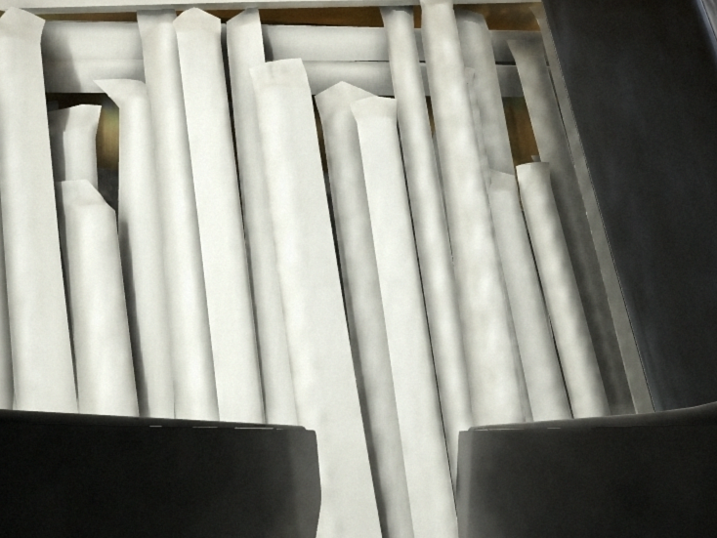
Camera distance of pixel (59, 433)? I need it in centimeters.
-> 2.6 cm
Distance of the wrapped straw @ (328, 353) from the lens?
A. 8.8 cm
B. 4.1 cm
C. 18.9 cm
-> C.
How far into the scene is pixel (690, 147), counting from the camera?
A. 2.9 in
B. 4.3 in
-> B.
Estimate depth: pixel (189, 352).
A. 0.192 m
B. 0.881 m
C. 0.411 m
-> A.
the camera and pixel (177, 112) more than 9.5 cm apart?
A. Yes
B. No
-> A.
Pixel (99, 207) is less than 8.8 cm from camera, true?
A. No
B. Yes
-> A.
